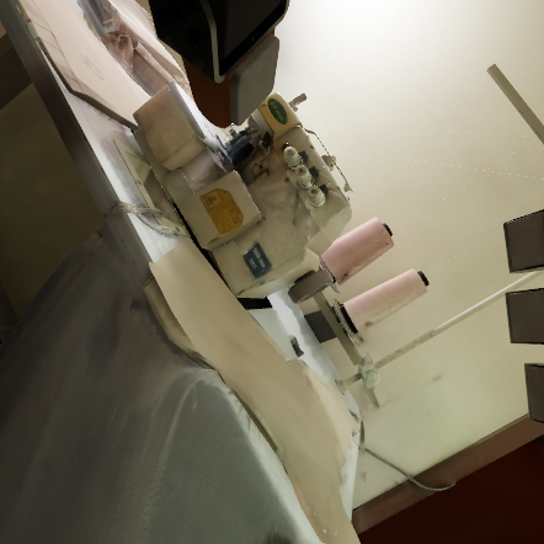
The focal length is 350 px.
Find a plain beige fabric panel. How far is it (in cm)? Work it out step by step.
Position in the image: (203, 304)
Edge pixels: (174, 246), (345, 510)
Size in the image = √((345 − 174)² + (510 − 246)²) = 315 px
Physical size ≈ 36.4 cm
Distance = focal length × physical size ÷ size in the image = 350 × 36.4 ÷ 315 = 40.4 cm
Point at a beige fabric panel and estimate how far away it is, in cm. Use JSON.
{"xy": [89, 60], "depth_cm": 48.9}
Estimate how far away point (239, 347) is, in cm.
39.3
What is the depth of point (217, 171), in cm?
49.4
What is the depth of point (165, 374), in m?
0.333
